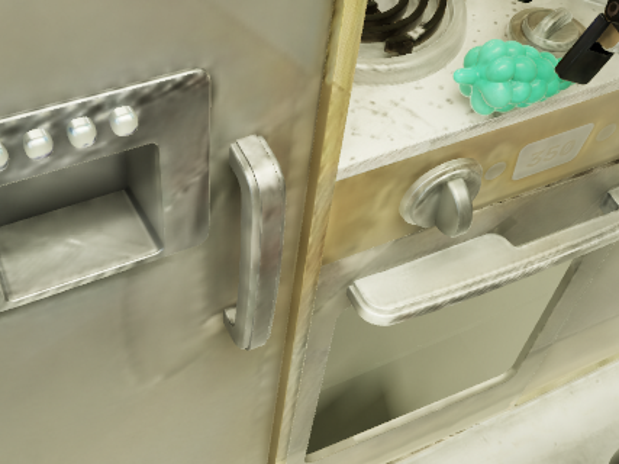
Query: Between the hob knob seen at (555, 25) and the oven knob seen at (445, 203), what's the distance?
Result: 131 millimeters
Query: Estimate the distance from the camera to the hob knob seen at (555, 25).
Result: 539 millimeters
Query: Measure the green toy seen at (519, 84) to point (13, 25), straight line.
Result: 280 millimeters
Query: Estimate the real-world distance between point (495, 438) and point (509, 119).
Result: 583 millimeters
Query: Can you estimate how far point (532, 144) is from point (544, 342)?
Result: 362 millimeters
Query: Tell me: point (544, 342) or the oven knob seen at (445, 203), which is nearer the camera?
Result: The oven knob seen at (445, 203)
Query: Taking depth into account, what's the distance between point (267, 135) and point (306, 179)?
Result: 52 millimeters
